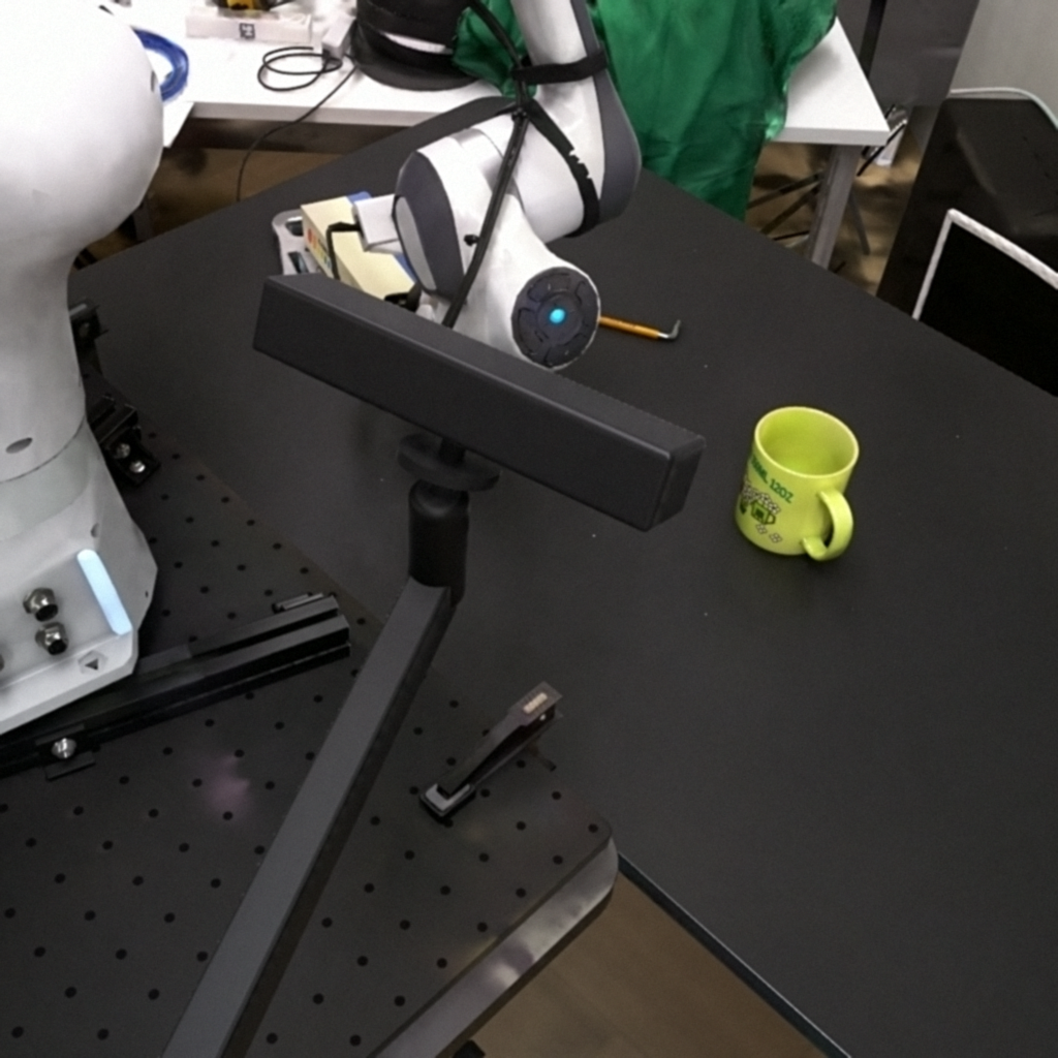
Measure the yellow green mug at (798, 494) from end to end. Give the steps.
True size ≈ 12.5 cm
Endpoints: (787, 554), (814, 409)
Apparent size = √((814 - 787)² + (554 - 409)²) = 147 px
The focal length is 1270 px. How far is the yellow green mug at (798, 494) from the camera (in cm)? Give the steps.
Depth = focal length × true size / apparent size = 1270 × 12.5 / 147 = 108.0 cm
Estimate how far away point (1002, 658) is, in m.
1.027
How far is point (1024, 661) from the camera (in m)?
1.027
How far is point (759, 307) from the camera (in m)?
1.328
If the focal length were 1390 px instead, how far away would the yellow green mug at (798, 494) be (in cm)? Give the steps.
Depth = focal length × true size / apparent size = 1390 × 12.5 / 147 = 118.2 cm
